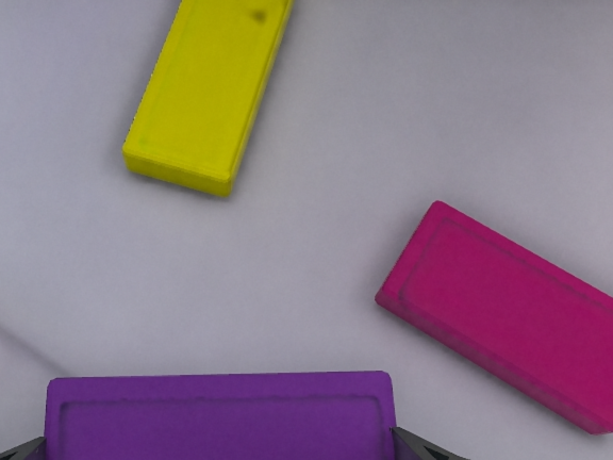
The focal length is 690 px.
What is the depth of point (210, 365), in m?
0.173
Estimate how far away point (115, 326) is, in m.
0.176
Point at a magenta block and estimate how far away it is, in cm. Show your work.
Pixel: (468, 267)
Edges: (490, 372), (555, 265)
Apparent size = √((555 - 490)² + (372 - 265)²) = 125 px
True size ≈ 3.1 cm
Distance from the camera = focal length · true size / apparent size = 690 · 3.1 / 125 = 17.1 cm
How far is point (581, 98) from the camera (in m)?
0.199
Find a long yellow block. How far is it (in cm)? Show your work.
Pixel: (197, 67)
Edges: (155, 66), (260, 101)
Apparent size = √((260 - 155)² + (101 - 66)²) = 111 px
True size ≈ 3.1 cm
Distance from the camera = focal length · true size / apparent size = 690 · 3.1 / 111 = 19.3 cm
